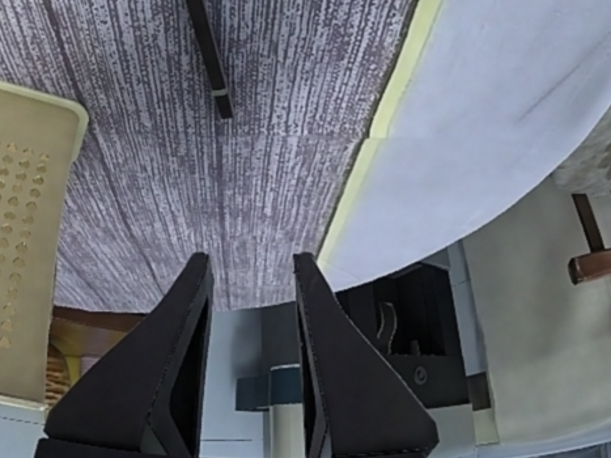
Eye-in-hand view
Along the tool axis, the black chopstick at (x=203, y=32) sits beyond the tool tip by 9 cm.
For alignment with the black chopstick at (x=203, y=32), the direction of travel is left.
Compared with the fingertips, the surface at (x=1, y=43) sits off to the side by 13 cm to the left.
The left/right gap between the gripper fingers and the surface at (x=107, y=41) measures 7 cm to the left.
